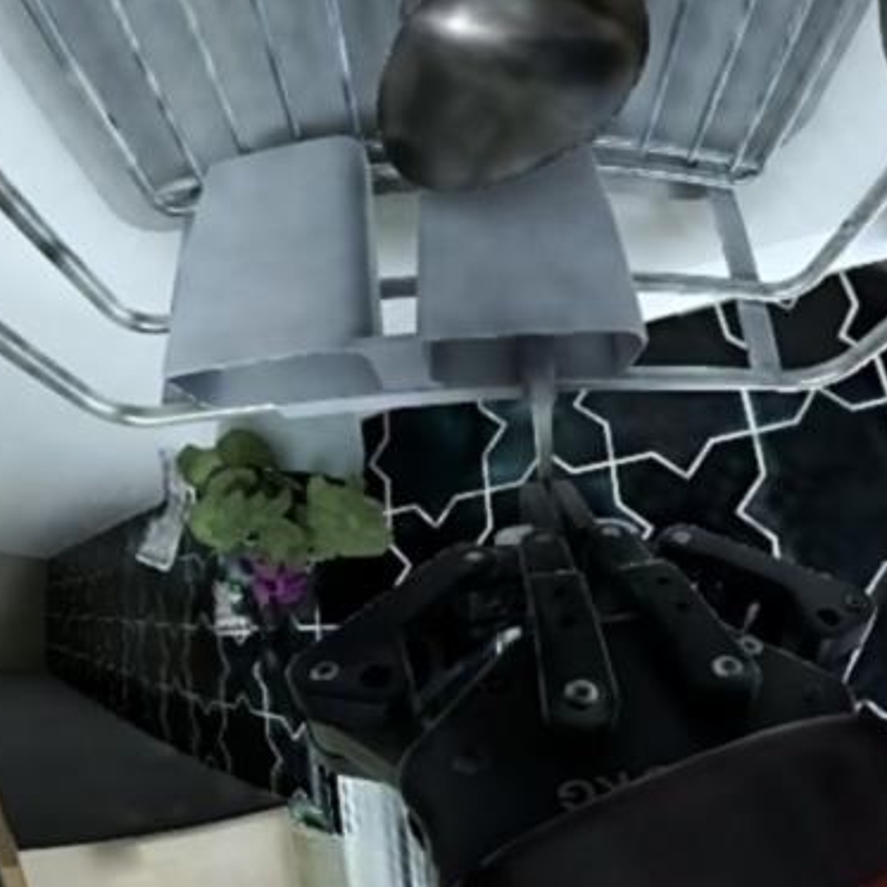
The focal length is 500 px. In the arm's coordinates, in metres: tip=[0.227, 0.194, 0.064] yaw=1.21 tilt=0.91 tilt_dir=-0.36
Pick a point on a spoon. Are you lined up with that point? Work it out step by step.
Spoon: pixel (464, 98)
Spot straight below the gripper: (531, 394)
Gap right in the image ≈ -0.020 m
Gap up in the image ≈ 0.079 m
Image right, in the arm's axes = (cos(yaw), sin(yaw)) = (cos(1.21), sin(1.21)) = (0.353, 0.936)
Image up, in the arm's axes = (-sin(yaw), cos(yaw)) = (-0.936, 0.353)
Move = gap right · image right + gap up · image up = -0.020 · (0.353, 0.936) + 0.079 · (-0.936, 0.353) = (-0.081, 0.009) m
Target = tip + move = (0.227, 0.194) + (-0.081, 0.009) = (0.146, 0.203) m
Length of the move = √((-0.081)² + 0.009²) = 0.081 m
Lined up (within 0.02 m)? 0.081 ≥ 0.02, so no
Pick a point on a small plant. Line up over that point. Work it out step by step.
Small plant: pixel (281, 460)
Spot straight below the gripper: (531, 394)
Gap right in the image ≈ -0.149 m
Gap up in the image ≈ -0.148 m
Image right, in the arm's axes = (cos(yaw), sin(yaw)) = (cos(1.21), sin(1.21)) = (0.353, 0.936)
Image up, in the arm's axes = (-sin(yaw), cos(yaw)) = (-0.936, 0.353)
Move = gap right · image right + gap up · image up = -0.149 · (0.353, 0.936) + (-0.148) · (-0.936, 0.353) = (0.086, -0.192) m
Target = tip + move = (0.227, 0.194) + (0.086, -0.192) = (0.313, 0.002) m
Length of the move = √(0.086² + (-0.192)²) = 0.210 m
Already lined up (within 0.02 m)? 0.210 ≥ 0.02, so no
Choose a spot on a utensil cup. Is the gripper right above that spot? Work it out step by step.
Utensil cup: pixel (286, 260)
Spot straight below the gripper: (531, 394)
Gap right in the image ≈ -0.079 m
Gap up in the image ≈ 0.049 m
Image right, in the arm's axes = (cos(yaw), sin(yaw)) = (cos(1.21), sin(1.21)) = (0.353, 0.936)
Image up, in the arm's axes = (-sin(yaw), cos(yaw)) = (-0.936, 0.353)
Move = gap right · image right + gap up · image up = -0.079 · (0.353, 0.936) + 0.049 · (-0.936, 0.353) = (-0.074, -0.057) m
Target = tip + move = (0.227, 0.194) + (-0.074, -0.057) = (0.153, 0.137) m
Length of the move = √((-0.074)² + (-0.057)²) = 0.093 m
Lined up (within 0.02 m)? 0.093 ≥ 0.02, so no
